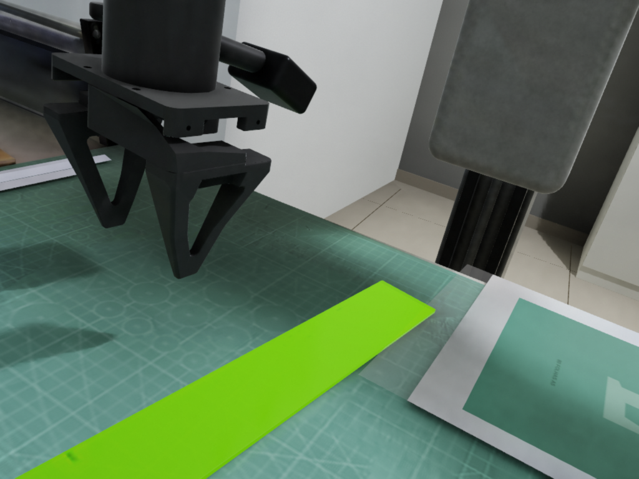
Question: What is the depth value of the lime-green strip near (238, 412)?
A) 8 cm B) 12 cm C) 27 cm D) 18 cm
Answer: C) 27 cm

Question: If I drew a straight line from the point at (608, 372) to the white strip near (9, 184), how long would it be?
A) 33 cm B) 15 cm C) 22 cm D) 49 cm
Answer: D) 49 cm

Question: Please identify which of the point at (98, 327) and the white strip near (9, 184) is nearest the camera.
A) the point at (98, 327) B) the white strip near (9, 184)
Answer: A) the point at (98, 327)

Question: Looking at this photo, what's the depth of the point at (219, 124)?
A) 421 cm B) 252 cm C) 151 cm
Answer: C) 151 cm

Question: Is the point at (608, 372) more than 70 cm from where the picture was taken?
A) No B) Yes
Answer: A) No

